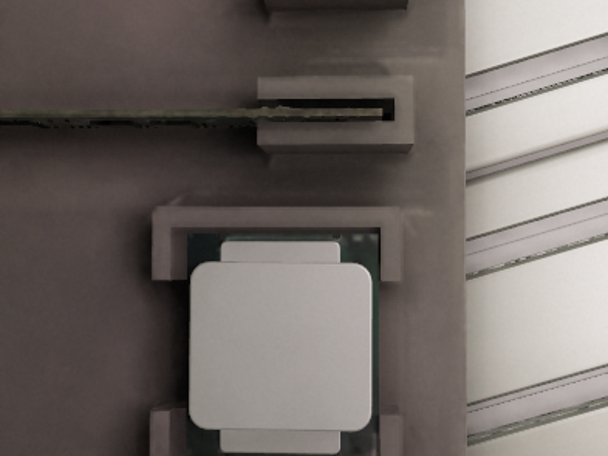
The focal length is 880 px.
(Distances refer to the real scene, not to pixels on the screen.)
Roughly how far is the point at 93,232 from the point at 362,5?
0.286 feet

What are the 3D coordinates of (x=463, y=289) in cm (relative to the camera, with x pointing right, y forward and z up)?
(3.9, 21.5, -1.5)

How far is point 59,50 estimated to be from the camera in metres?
0.22

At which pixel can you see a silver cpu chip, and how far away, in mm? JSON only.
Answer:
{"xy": [285, 359], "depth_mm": 203}

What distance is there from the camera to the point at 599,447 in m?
0.22

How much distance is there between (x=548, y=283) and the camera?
0.22 metres

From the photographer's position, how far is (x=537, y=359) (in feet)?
0.73

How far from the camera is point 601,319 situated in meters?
0.22

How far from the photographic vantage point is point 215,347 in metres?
0.20

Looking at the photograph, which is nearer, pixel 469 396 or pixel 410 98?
pixel 410 98

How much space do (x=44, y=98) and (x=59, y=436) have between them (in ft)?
0.28

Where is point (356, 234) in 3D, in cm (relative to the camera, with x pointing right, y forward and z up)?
(1.2, 20.7, -0.1)

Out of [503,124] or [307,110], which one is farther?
[503,124]

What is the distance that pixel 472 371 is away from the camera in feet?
0.73

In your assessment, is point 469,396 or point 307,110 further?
point 469,396

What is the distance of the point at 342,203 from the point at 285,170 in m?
0.02

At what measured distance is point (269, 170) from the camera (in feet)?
0.72

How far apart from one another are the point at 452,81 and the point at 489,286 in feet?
0.17
